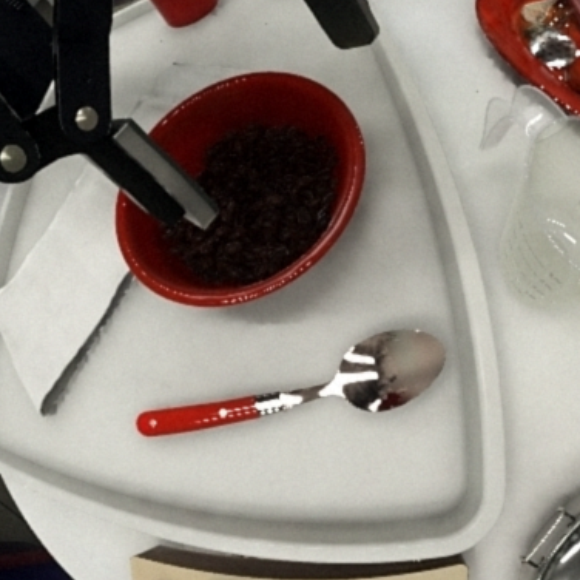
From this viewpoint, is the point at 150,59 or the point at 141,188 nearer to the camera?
the point at 141,188

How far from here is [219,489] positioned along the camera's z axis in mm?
200

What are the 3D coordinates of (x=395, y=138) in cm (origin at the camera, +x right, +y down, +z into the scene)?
(7.9, -10.5, 23.6)

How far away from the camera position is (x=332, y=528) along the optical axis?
0.561 ft

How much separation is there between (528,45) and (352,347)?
0.306 m

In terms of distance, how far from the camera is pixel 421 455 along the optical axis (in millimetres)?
179

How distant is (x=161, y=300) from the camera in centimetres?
25.0

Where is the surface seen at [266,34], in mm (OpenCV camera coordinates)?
(-18, -264, 310)

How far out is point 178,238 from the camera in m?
0.227

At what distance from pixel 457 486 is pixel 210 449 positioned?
0.481ft

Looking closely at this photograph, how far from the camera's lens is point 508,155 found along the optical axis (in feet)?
0.699

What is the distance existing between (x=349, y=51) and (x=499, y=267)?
22.4cm

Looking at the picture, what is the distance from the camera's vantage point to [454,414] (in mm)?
180

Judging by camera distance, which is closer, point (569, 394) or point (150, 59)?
point (569, 394)

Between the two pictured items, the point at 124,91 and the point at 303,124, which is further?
the point at 124,91

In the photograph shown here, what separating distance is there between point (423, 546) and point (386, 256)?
165 millimetres

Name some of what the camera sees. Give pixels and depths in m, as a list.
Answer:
- spoon [394,375]: 0.189 m

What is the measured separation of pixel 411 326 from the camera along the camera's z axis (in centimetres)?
20.1
